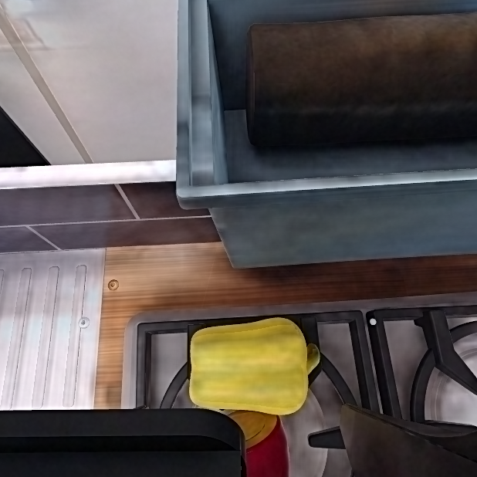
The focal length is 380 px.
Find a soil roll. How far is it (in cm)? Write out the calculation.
Pixel: (422, 95)
Edges: (385, 16), (391, 140)
Span in the image = √((391 − 385)² + (140 − 16)²) = 124 px
Actual span ≈ 5.0 cm
Depth = focal length × actual span / span in the image = 380 × 5.0 / 124 = 15.3 cm
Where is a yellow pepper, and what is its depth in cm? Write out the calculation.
Pixel: (252, 354)
Edges: (191, 363), (314, 367)
Span in the image = √((314 − 191)² + (367 − 363)²) = 123 px
Actual span ≈ 6.2 cm
Depth = focal length × actual span / span in the image = 380 × 6.2 / 123 = 19.2 cm
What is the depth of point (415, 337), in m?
0.234
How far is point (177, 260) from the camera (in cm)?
26.5
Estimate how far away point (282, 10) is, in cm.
15.2
